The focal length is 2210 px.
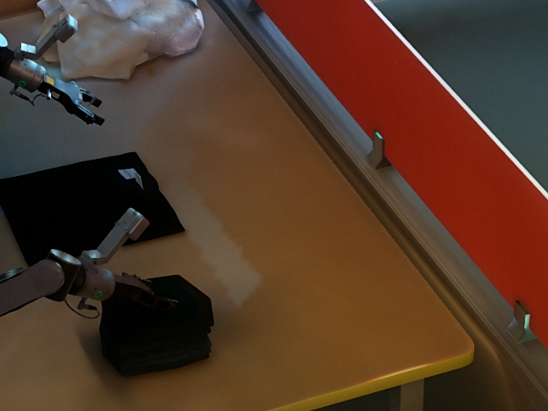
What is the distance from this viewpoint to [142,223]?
389.1cm

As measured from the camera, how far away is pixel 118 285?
3915 mm

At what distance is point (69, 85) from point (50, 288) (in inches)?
32.86

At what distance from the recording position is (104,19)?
4966 millimetres

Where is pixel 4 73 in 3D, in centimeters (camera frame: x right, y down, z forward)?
(-54.0, -26.5, 443.0)

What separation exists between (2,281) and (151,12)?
53.51 inches

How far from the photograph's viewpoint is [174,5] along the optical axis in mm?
5052

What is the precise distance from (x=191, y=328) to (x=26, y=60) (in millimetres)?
753

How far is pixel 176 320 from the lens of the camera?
404.1 cm

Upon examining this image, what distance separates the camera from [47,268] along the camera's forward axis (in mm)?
3772

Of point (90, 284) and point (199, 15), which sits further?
point (199, 15)

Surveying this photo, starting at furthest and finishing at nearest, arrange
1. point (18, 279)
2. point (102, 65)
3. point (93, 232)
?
point (102, 65)
point (93, 232)
point (18, 279)

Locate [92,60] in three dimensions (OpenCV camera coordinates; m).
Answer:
(-0.401, -0.320, 4.904)

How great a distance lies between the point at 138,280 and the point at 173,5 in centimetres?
120.4

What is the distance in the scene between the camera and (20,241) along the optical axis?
4.396m

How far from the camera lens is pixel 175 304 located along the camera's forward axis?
400.4 cm

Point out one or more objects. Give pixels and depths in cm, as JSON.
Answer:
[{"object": "black angular slab", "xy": [123, 363], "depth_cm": 404.0}]

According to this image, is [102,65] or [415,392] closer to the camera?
[415,392]
